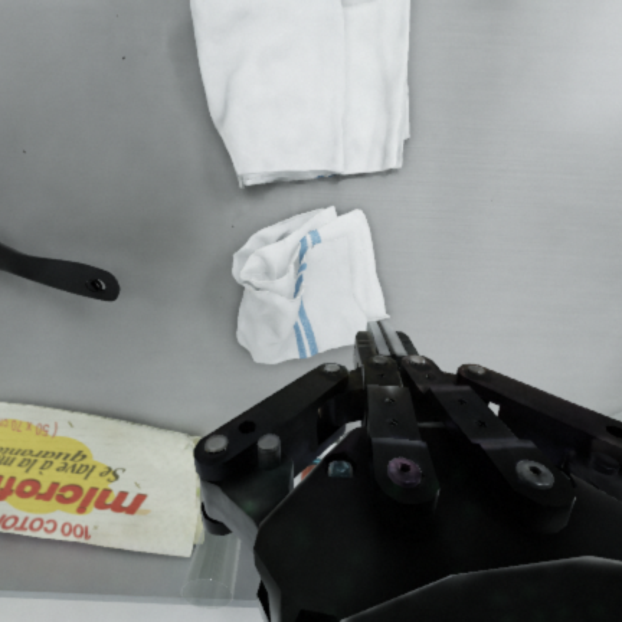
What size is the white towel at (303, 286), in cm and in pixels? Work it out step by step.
Actual span ≈ 16.0 cm
Edge pixels: (288, 219), (319, 352)
Span in pixels = sqrt((319 - 288)^2 + (352 - 219)^2) = 137 px
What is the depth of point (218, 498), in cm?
8.4
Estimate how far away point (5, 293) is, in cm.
42.5
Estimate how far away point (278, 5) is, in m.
0.281
